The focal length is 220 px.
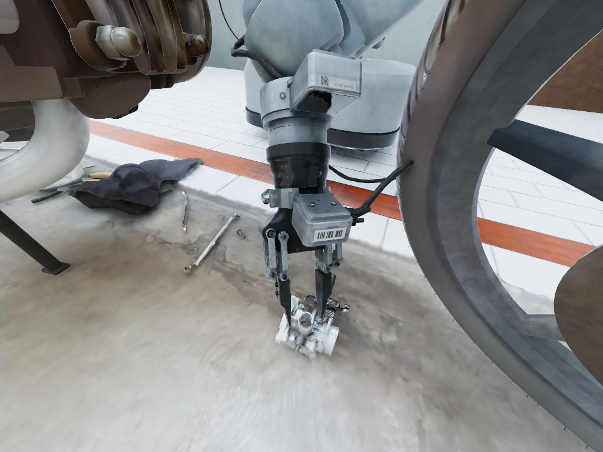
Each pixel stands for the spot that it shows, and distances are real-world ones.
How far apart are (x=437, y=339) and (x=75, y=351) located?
0.524 metres

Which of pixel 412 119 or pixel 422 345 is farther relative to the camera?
pixel 422 345

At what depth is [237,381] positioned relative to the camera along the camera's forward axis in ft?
0.954

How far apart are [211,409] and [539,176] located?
111.3 centimetres

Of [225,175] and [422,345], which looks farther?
[225,175]

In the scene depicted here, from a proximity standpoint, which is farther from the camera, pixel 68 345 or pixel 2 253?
pixel 2 253

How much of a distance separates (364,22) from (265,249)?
265mm

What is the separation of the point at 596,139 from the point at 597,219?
47.36 inches

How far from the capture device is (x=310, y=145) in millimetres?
207

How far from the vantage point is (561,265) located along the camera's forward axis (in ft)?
1.404

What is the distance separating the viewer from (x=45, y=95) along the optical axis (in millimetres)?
97

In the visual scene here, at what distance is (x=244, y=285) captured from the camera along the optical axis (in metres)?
0.406

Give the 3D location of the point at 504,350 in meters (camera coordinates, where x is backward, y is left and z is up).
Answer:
(-0.270, -0.245, -0.150)

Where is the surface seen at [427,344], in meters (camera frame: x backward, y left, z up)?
(-0.342, -0.193, -0.180)

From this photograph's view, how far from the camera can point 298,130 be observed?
0.208 m

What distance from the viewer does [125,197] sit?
0.493m

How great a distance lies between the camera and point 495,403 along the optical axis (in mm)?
288
